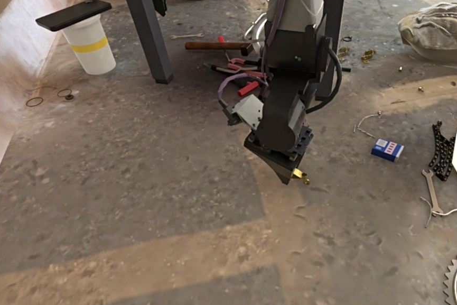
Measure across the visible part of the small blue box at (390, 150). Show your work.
Real span ≈ 5.7 cm
Edge pixels: (374, 145), (400, 154)
Apparent span = √((400 − 374)² + (154 − 145)²) = 28 px
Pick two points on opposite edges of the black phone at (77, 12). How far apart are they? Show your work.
Real span ≈ 18.8 cm
Edge pixels: (41, 26), (108, 2)
Apparent span = √((108 − 41)² + (26 − 2)²) = 71 px
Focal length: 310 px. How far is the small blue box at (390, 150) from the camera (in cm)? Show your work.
Distance = focal length × real span ÷ apparent span = 310 × 5.7 ÷ 28 = 63.1 cm
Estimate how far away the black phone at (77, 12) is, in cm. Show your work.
Distance = focal length × real span ÷ apparent span = 310 × 18.8 ÷ 71 = 82.1 cm
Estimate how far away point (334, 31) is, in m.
0.669
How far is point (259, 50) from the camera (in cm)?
87.3
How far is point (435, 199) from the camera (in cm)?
58.6
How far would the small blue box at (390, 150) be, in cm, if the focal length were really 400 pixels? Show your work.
Distance = focal length × real span ÷ apparent span = 400 × 5.7 ÷ 28 = 81.4 cm
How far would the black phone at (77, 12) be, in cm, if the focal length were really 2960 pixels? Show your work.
Distance = focal length × real span ÷ apparent span = 2960 × 18.8 ÷ 71 = 783.8 cm
